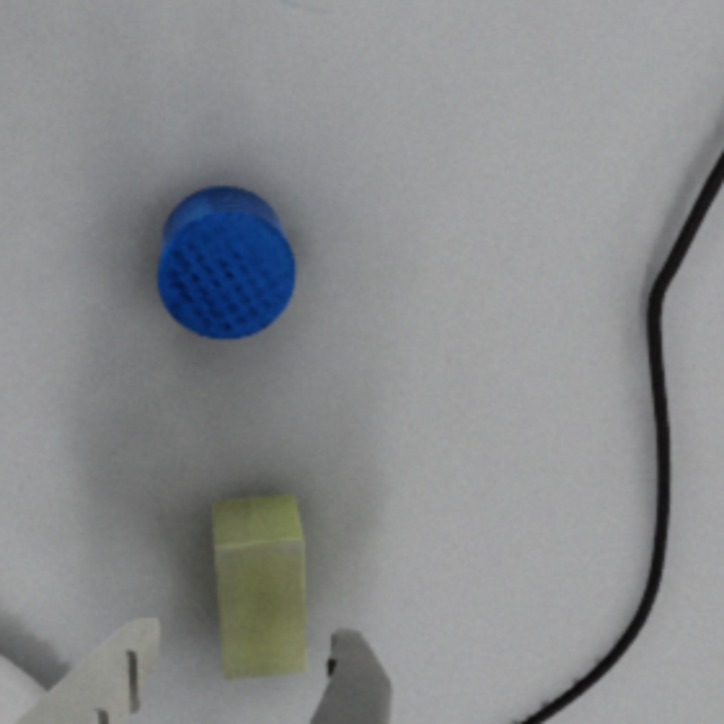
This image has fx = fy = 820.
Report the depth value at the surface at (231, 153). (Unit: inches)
6.5 inches
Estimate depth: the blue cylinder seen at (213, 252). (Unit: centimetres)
15.1 centimetres
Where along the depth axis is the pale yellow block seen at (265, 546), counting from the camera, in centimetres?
18.6 centimetres
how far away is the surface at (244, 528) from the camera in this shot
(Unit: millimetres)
190 millimetres
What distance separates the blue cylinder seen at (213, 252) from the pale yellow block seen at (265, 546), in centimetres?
7.1 centimetres
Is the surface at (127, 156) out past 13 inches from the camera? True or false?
false
